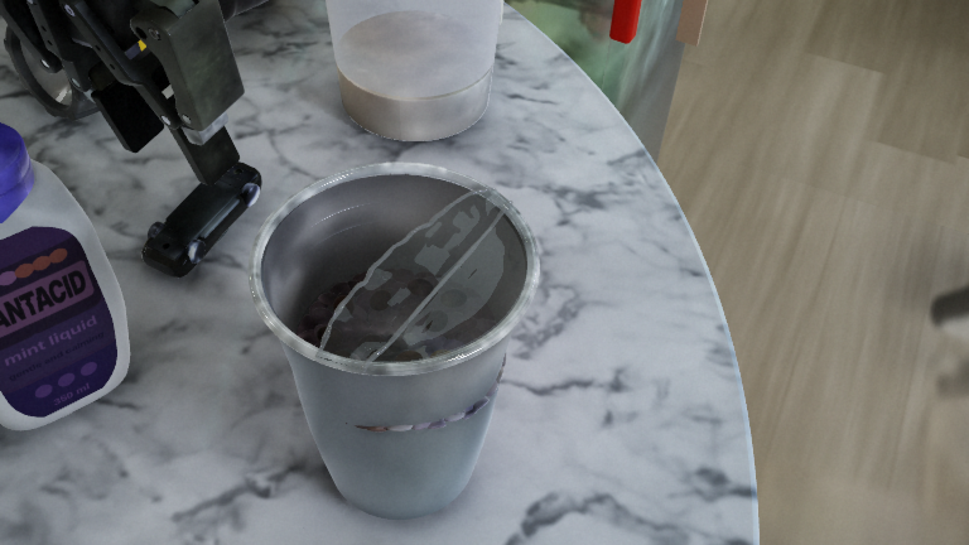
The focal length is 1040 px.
<question>how wide would u say the grey tumbler is
(in inches) Roughly is fine.</question>
<answer>4 inches</answer>
